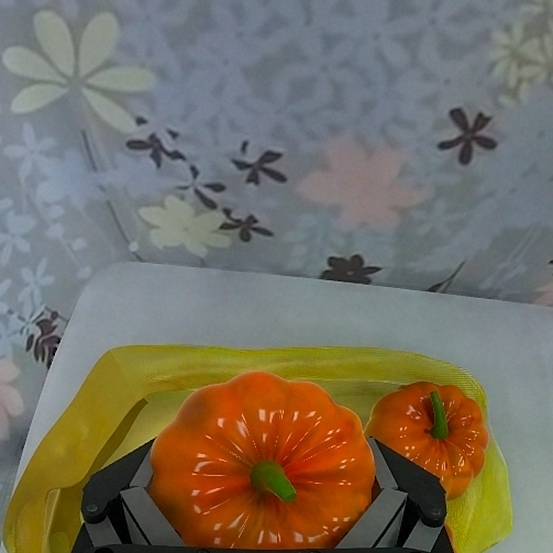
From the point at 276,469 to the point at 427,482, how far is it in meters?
0.05

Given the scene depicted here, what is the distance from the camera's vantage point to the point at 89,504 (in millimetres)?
96

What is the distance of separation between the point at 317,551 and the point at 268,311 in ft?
0.87

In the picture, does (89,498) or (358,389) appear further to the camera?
(358,389)

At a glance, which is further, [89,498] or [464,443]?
[464,443]

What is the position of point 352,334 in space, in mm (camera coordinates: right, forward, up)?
(64, 317, -49)

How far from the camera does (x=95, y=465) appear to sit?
23.5 cm

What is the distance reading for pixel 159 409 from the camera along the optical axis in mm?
268

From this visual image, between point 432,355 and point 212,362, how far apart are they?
189 millimetres

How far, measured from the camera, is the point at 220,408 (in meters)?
0.12

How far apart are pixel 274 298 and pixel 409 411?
0.17m

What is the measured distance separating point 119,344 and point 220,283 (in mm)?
107

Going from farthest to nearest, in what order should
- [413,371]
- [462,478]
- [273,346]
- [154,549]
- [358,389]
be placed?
[273,346]
[358,389]
[413,371]
[462,478]
[154,549]

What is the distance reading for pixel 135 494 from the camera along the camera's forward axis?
104mm

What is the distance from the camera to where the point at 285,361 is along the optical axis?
22.8 centimetres

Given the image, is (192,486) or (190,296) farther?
(190,296)

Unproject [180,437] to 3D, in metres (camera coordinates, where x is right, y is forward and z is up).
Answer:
(-0.031, 0.114, -0.052)

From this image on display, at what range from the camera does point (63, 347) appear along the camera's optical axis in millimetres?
302

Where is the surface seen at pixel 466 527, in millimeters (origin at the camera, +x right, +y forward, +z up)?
(116, 177, -148)

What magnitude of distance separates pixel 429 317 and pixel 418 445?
15.8 cm

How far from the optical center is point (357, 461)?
11.1 cm

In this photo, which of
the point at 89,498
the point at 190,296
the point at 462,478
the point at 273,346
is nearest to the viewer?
the point at 89,498

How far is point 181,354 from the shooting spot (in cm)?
22.4
